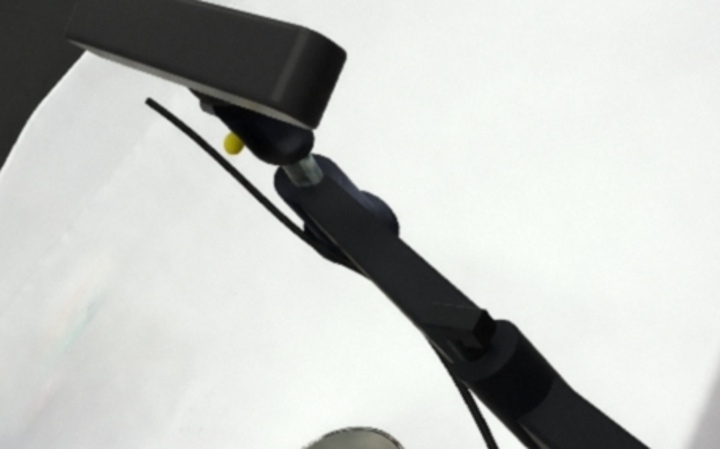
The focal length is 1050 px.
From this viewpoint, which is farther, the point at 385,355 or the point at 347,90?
the point at 347,90

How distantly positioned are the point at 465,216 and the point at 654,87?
0.183 m

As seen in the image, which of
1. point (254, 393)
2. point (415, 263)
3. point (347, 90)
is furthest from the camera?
point (347, 90)

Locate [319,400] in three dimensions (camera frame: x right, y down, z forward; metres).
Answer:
(-0.031, 0.134, 0.800)

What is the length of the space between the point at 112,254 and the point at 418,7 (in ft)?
1.414

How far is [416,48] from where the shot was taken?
109.3 centimetres

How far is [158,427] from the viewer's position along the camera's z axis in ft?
2.901

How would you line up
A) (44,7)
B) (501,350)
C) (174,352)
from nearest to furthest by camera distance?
(501,350) → (174,352) → (44,7)

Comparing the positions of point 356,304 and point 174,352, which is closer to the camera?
point 356,304

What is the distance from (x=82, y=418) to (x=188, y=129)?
0.514 meters

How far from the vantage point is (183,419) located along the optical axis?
874 mm

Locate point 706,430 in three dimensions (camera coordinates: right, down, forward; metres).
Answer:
(0.202, 0.120, 0.620)

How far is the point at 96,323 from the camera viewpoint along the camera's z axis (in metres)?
1.061

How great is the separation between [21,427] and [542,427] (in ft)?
2.532

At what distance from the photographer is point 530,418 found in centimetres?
34.8

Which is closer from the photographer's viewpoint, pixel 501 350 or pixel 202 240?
pixel 501 350

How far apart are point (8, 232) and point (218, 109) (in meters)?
0.814

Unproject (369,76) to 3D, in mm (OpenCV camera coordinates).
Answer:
(10, -157, 1111)

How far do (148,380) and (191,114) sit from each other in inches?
17.70

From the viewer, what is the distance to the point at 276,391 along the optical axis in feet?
2.740

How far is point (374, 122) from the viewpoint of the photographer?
1.043m

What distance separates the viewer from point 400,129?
1005mm

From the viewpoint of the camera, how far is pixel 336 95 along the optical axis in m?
1.124
